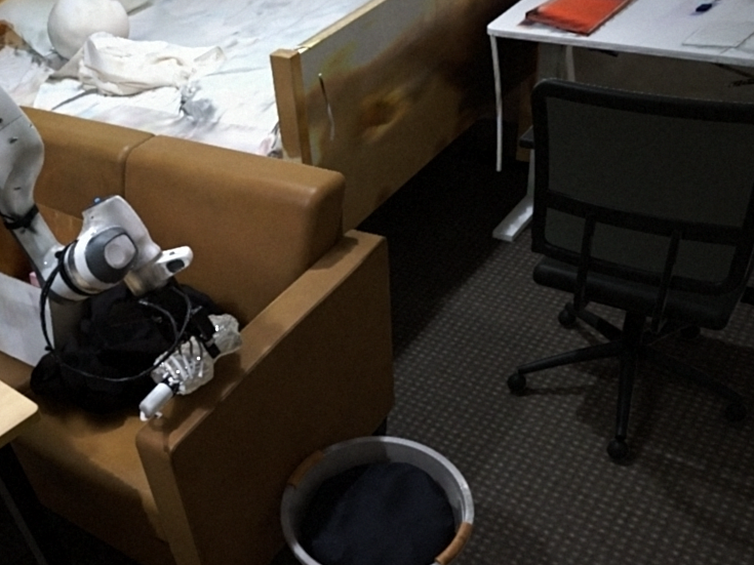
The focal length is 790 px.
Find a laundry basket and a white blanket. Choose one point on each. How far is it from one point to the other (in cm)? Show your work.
Laundry basket: pixel (296, 501), depth ≈ 183.2 cm
White blanket: pixel (136, 67), depth ≈ 274.5 cm
Offset in the image plane ≈ 146.1 cm
Depth offset = 274.5 − 183.2 = 91.3 cm
Total distance = √(offset in the image plane² + depth offset²) = √(146.1² + 91.3²) = 172.3 cm
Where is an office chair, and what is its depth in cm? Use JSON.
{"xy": [613, 204], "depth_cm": 181.1}
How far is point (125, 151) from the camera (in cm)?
204.5
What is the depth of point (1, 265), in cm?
224.6
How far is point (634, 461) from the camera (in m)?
2.16
